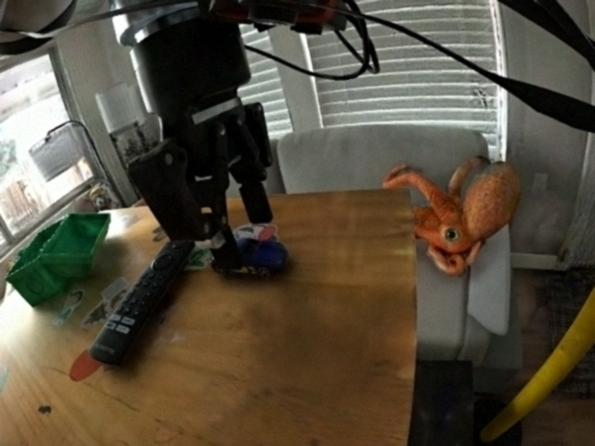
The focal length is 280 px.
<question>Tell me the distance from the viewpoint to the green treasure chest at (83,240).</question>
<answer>35.5 centimeters.</answer>
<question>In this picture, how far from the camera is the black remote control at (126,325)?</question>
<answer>18.4 centimeters.</answer>
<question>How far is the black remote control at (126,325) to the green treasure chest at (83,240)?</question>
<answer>27.4 centimeters.</answer>
